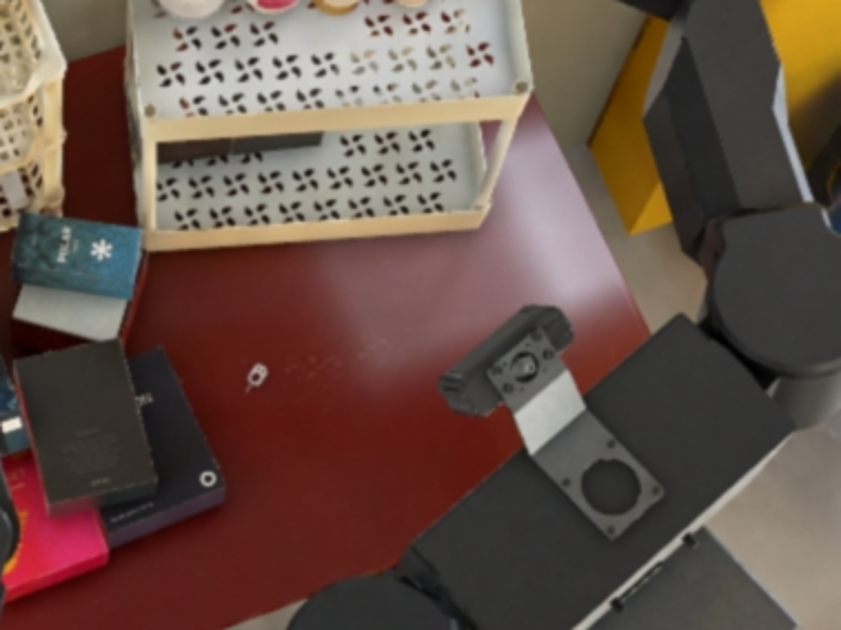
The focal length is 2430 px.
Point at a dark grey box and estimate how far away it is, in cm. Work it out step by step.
Position in the image: (61, 420)
Opposite edges: (66, 348), (104, 505)
Size in pixels = sqrt((104 - 66)**2 + (505 - 348)**2) = 162 px
True size ~ 14.9 cm
Distance = focal length * true size / size in pixels = 2430 * 14.9 / 162 = 223.5 cm
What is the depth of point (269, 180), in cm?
242.3
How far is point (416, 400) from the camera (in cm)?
234.1
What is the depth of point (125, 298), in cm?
230.2
